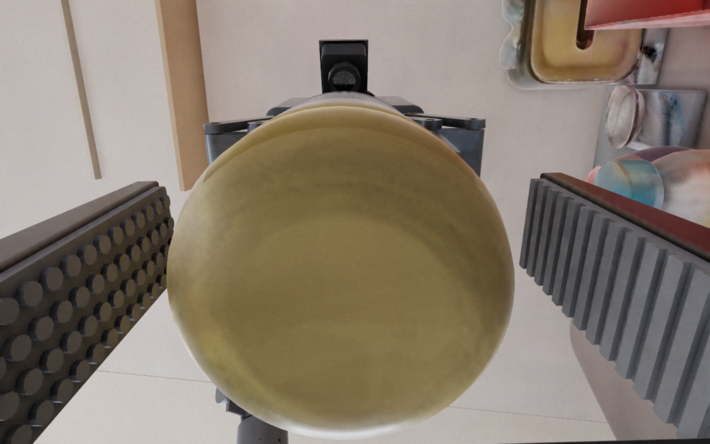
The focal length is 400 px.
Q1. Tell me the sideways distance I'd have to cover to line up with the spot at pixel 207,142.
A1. 6 centimeters to the left

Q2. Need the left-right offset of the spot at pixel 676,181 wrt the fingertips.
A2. 19 centimeters to the right

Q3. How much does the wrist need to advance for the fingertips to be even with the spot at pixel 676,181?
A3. 12 centimeters

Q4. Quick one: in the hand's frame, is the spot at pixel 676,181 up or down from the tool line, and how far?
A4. 2 centimeters down

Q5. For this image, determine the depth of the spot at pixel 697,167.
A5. 23 centimeters

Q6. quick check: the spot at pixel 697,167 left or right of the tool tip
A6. right

